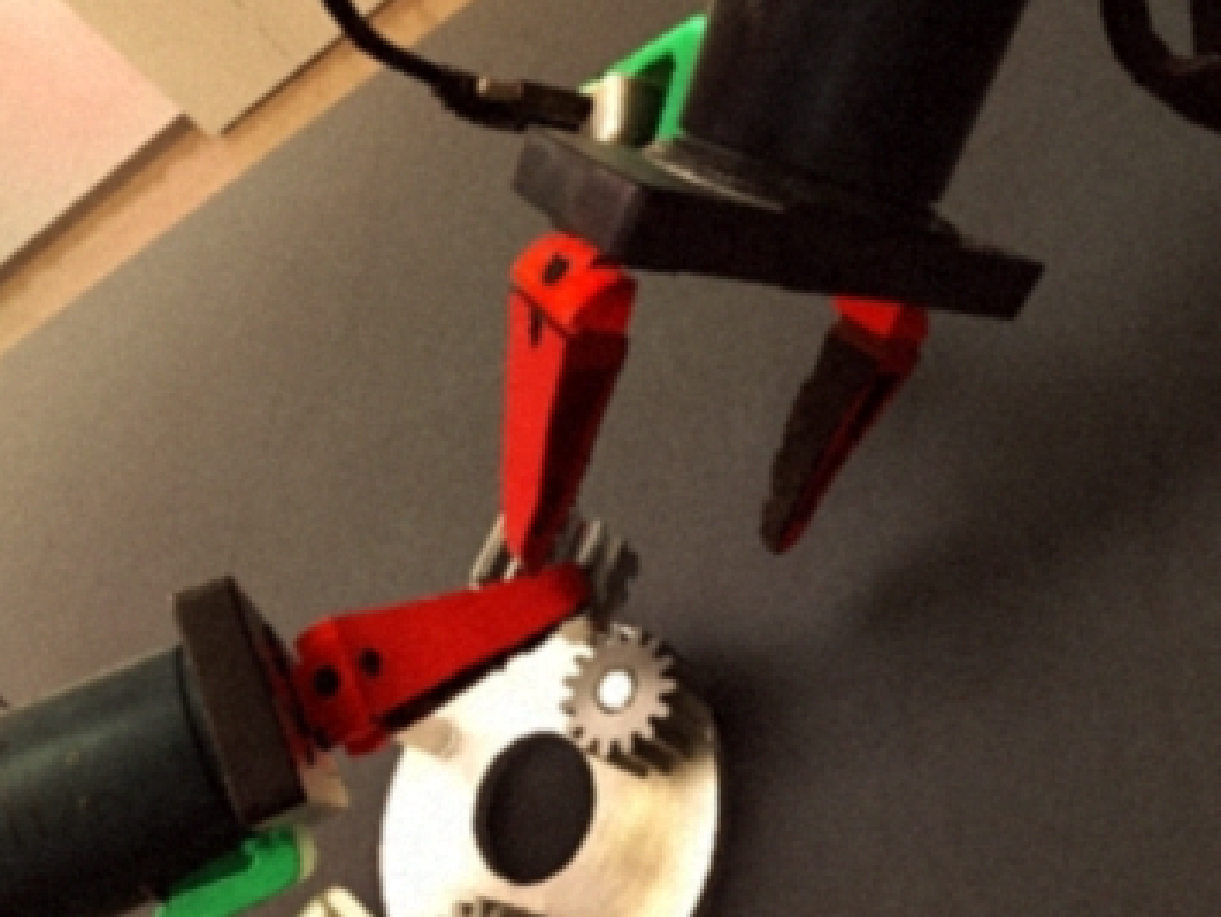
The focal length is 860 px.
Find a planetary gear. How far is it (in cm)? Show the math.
Position in the image: (650, 732)
Edges: (579, 673), (706, 736)
Span in the image = √((706 − 579)² + (736 − 673)²) = 142 px
Physical span ≈ 4.4 cm
Distance from the camera = focal length × physical span ÷ span in the image = 860 × 4.4 ÷ 142 = 26.6 cm
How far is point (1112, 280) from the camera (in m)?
0.28
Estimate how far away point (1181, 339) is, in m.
0.26
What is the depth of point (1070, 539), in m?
0.24
